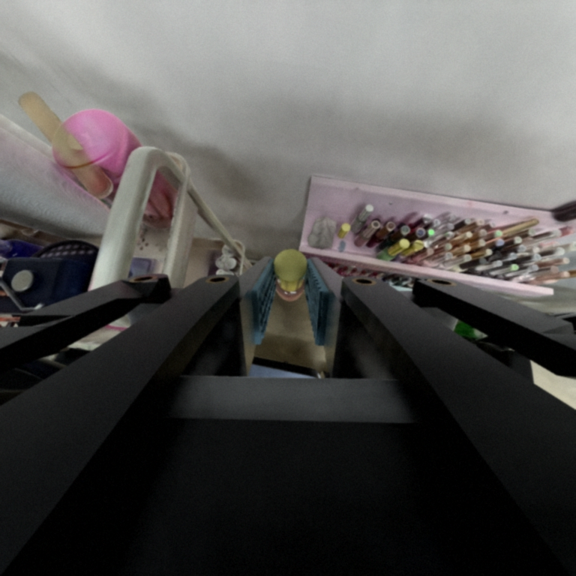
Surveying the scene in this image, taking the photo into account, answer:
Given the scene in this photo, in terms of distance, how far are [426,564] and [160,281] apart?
59 mm

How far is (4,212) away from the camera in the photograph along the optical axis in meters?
0.139

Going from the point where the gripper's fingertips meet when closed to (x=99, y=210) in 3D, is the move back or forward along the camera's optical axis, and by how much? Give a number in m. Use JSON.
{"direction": "forward", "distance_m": 0.075}

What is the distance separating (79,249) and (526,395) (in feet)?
0.998

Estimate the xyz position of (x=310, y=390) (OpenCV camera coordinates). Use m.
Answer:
(0.003, 0.013, 0.021)

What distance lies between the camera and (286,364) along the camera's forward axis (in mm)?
874

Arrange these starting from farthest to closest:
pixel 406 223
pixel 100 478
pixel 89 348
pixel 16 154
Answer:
pixel 406 223
pixel 89 348
pixel 16 154
pixel 100 478

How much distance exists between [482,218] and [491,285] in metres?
0.148

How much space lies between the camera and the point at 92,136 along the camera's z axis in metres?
0.154

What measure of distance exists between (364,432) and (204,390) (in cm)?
1.8

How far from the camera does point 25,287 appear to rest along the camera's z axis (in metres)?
0.149

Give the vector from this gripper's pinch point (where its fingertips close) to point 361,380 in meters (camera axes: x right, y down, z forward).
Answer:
(0.008, 0.020, -0.091)

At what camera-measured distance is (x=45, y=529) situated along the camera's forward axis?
8 mm

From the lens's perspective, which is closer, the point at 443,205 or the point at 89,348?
the point at 89,348

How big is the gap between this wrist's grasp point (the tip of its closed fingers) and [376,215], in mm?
393

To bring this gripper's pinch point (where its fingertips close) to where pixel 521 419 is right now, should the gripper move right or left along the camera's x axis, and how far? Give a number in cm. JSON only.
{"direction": "right", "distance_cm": 1.6}

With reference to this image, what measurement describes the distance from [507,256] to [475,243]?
0.063 meters

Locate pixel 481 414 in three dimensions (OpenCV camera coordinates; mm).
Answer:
(15, 10, 13)

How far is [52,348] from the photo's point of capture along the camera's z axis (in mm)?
24

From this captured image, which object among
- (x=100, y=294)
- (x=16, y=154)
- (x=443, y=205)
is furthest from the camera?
(x=443, y=205)

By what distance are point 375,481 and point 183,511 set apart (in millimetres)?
14

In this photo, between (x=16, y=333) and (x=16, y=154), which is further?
(x=16, y=154)

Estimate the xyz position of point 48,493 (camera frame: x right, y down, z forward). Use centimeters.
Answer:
(-1.3, 1.1, 0.9)

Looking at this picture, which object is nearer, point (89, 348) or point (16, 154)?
point (16, 154)

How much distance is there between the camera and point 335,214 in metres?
0.422

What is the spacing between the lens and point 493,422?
0.012 metres

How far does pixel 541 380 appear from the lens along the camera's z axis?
53.1cm
